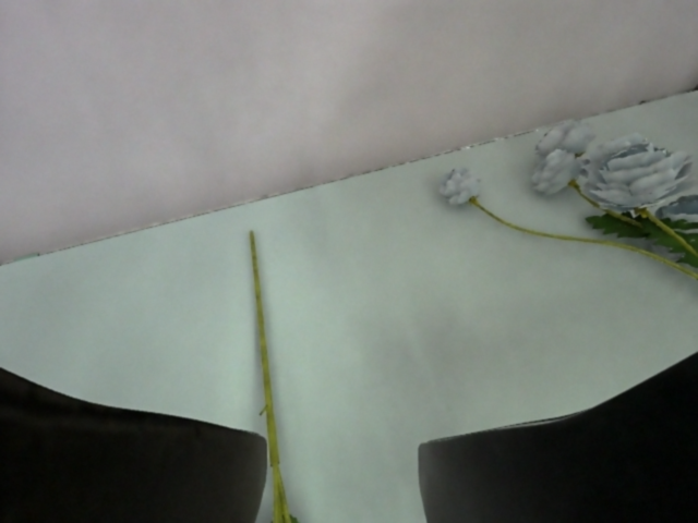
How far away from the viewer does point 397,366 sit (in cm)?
24.4

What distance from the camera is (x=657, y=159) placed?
236 millimetres

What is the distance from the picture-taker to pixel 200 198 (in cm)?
40.2

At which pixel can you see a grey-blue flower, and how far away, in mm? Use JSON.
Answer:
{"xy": [627, 184], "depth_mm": 249}

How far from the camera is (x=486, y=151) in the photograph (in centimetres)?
41.9

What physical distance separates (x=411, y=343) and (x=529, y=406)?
100 mm

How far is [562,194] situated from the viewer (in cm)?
35.3

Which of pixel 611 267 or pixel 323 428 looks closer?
pixel 323 428

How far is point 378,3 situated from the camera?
11.43 inches

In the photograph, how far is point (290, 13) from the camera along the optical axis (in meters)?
0.276

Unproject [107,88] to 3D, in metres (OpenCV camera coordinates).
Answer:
(-0.243, -0.174, 0.280)

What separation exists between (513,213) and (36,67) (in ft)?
1.671

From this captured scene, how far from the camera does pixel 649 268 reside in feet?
0.923

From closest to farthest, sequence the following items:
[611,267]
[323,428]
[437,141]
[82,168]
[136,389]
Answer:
1. [323,428]
2. [136,389]
3. [611,267]
4. [82,168]
5. [437,141]

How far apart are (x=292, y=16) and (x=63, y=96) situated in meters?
0.240

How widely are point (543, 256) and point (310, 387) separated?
27.5 centimetres

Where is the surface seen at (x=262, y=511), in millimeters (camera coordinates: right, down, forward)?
(-60, 174, 193)

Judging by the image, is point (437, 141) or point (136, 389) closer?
point (136, 389)
